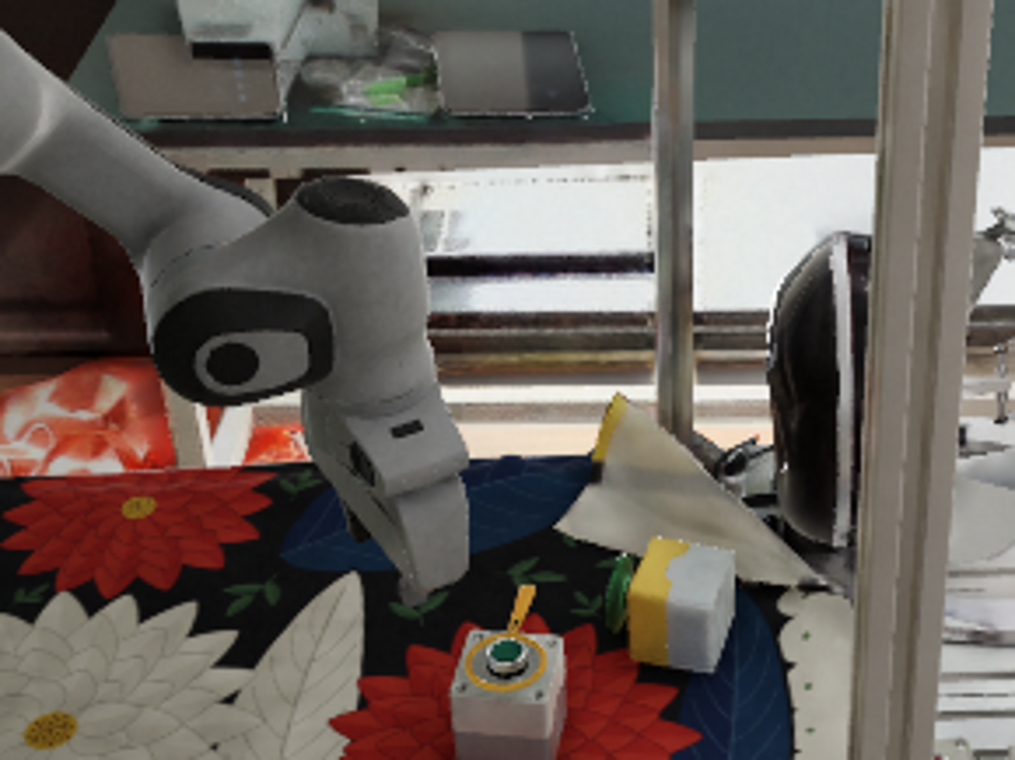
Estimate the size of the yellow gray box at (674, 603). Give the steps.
True span: about 10.1 cm
Edge pixels: (605, 592), (734, 613)
Span in the image = sqrt((734 - 605)^2 + (613 - 592)^2) = 131 px
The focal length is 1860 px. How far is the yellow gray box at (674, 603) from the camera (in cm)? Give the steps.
Depth = focal length * true span / span in the image = 1860 * 10.1 / 131 = 143.4 cm
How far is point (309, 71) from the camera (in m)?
2.363
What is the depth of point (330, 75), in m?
2.353
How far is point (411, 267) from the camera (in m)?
1.178
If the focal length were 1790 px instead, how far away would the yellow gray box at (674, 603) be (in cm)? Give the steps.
Depth = focal length * true span / span in the image = 1790 * 10.1 / 131 = 138.0 cm
